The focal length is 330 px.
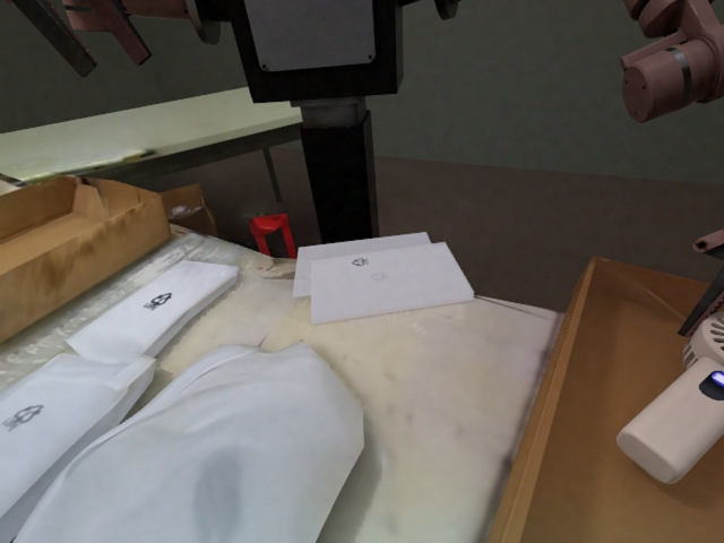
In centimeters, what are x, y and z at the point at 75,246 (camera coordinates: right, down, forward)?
(-37.1, -3.3, 43.1)

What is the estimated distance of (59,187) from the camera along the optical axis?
63.0cm

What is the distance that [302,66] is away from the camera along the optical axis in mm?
611

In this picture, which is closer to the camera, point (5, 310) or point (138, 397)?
point (138, 397)

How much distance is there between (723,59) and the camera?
12.71 inches

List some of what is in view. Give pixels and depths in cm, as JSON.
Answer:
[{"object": "flat white packaging", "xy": [397, 252], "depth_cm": 44.8}, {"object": "brown cardboard box", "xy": [55, 252], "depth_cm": 41.2}, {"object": "white mini fan", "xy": [660, 444], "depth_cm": 19.7}, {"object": "red stool", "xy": [265, 225], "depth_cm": 128.6}]

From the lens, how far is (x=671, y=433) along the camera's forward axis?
200 millimetres

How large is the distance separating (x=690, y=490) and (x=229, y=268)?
0.481 meters

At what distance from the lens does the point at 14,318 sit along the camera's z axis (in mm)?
396

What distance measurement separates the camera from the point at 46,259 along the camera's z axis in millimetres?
405

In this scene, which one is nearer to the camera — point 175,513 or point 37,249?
point 175,513

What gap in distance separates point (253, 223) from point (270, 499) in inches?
47.75

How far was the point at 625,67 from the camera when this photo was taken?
380 mm

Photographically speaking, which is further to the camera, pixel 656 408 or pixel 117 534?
pixel 656 408

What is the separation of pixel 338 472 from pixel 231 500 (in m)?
0.067

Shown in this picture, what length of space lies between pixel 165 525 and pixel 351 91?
65.9 centimetres

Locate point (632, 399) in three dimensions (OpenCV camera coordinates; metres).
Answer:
(0.213, 0.101, 0.262)

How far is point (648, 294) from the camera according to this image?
0.320 metres
